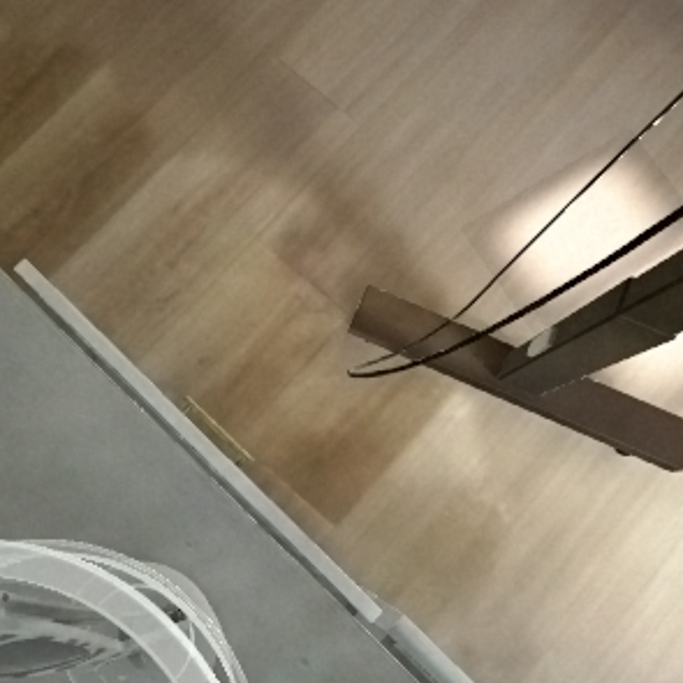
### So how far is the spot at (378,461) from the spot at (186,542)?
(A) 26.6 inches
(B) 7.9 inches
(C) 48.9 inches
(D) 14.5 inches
(A) 26.6 inches

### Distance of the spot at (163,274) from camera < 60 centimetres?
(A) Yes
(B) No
(B) No

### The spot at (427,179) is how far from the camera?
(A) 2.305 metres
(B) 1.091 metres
(B) 1.091 metres

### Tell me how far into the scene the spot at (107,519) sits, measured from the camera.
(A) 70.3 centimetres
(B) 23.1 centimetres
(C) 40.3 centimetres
(B) 23.1 centimetres

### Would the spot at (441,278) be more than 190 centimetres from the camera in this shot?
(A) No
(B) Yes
(A) No

